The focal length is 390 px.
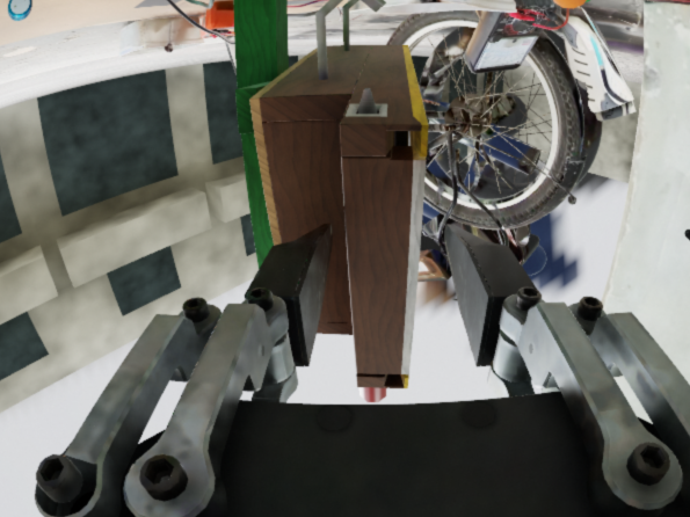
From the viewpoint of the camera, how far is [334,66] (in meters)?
0.177

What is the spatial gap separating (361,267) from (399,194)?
32 millimetres

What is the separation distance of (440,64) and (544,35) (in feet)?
1.607

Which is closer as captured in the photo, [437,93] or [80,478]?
[80,478]

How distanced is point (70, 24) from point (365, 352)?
2.220 ft

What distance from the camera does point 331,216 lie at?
0.540ft

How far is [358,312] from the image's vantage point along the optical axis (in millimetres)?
151

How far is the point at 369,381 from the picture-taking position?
0.594 feet

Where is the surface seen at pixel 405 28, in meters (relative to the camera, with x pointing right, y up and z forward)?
(0.117, 0.476, 0.698)

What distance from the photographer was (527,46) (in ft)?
1.596

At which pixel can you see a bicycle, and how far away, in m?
[559, 164], 0.614 m

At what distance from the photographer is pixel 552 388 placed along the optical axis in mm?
73

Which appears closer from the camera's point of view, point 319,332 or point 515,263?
point 515,263

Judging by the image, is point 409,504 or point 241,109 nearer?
point 409,504

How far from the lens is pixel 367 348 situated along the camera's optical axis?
0.165 m

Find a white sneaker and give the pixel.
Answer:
(580, 39)

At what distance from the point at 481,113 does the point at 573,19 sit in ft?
0.895

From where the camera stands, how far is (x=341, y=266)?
0.595ft

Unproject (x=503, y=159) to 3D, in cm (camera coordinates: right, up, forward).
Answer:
(40.9, 25.7, 92.2)
